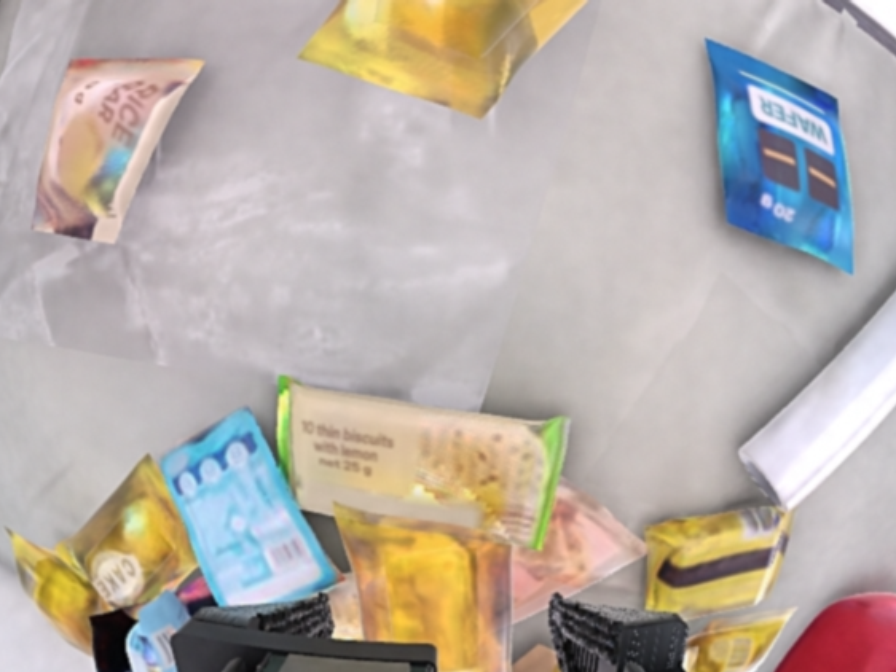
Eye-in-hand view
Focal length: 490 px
Operator: From the fingertips, how far forward (along the gripper axis) is the light blue flat sachet in inches? Roughly is fine. Tell me briefly.
Robot: Estimated 1 inch.
Operator: What's the spacing between the jaw tips and point [182, 609] in inches? Roughly is fine. Answer in a sentence.
Robot: It's 6 inches.
Operator: Sideways, where's the light blue flat sachet compared to the fingertips in inches? Roughly is fine. Answer in a sentence.
Robot: I'd say 4 inches to the left.
